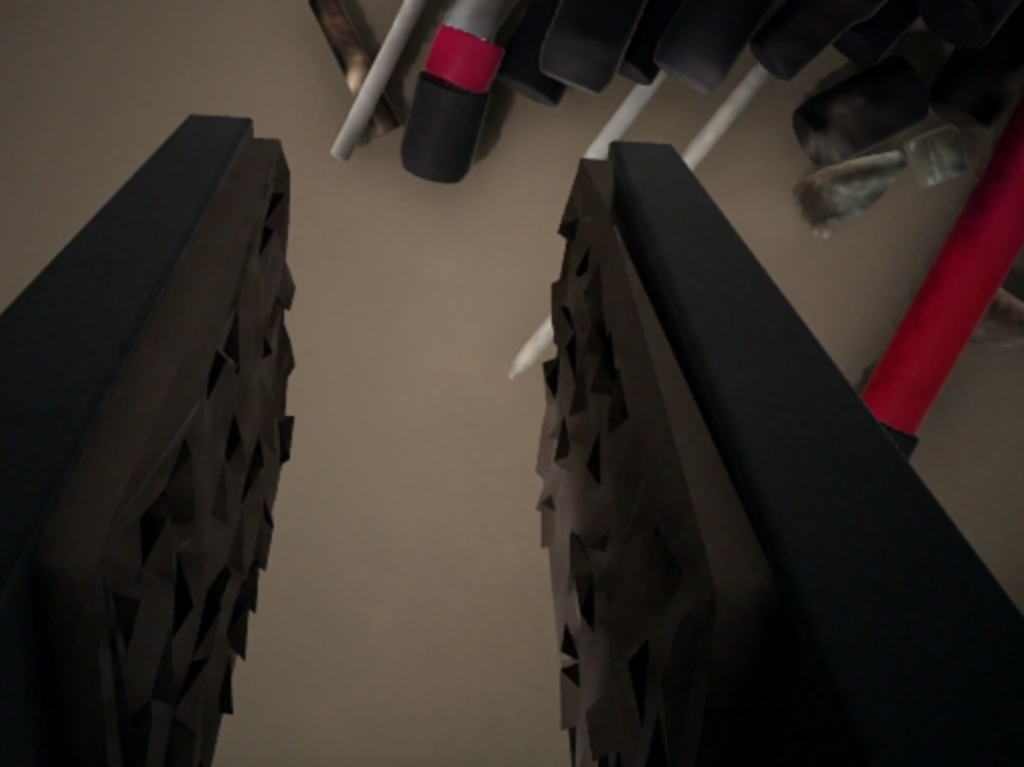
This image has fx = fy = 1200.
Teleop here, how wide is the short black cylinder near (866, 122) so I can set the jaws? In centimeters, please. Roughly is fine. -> about 1 centimeter
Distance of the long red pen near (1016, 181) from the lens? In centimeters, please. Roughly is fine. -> about 17 centimeters
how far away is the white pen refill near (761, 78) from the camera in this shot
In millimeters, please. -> about 174 millimeters
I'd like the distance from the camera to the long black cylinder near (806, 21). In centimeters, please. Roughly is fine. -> about 16 centimeters
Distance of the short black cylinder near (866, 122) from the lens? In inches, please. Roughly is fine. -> about 7 inches
